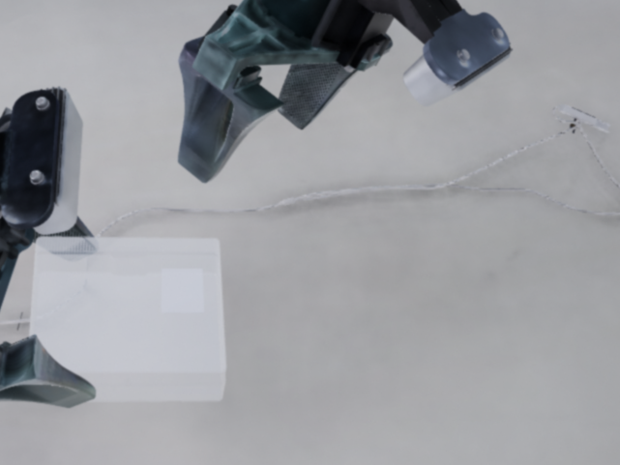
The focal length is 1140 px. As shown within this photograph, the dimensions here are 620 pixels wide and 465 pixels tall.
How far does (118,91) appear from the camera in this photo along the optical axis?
82.5 cm

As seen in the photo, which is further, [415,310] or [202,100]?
[415,310]

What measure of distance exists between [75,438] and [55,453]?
1.5 centimetres

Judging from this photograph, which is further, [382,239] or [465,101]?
[465,101]

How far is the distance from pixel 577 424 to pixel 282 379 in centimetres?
17.6

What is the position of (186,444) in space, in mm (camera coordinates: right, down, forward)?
(-73, 124, 668)

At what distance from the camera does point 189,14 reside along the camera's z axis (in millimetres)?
874

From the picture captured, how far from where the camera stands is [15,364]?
557mm

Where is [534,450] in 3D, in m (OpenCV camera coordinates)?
(0.130, 0.126, 0.680)

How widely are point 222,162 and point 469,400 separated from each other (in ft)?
0.729

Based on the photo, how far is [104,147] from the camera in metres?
0.793

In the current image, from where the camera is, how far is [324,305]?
72.8cm

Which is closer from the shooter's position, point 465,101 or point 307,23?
point 307,23

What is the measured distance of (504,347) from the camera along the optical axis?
2.358 feet

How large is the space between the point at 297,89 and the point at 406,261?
0.482 ft

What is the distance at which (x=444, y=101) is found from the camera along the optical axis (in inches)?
32.86

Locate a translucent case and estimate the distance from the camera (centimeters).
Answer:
(154, 316), 63.1 centimeters

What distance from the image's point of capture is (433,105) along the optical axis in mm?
832
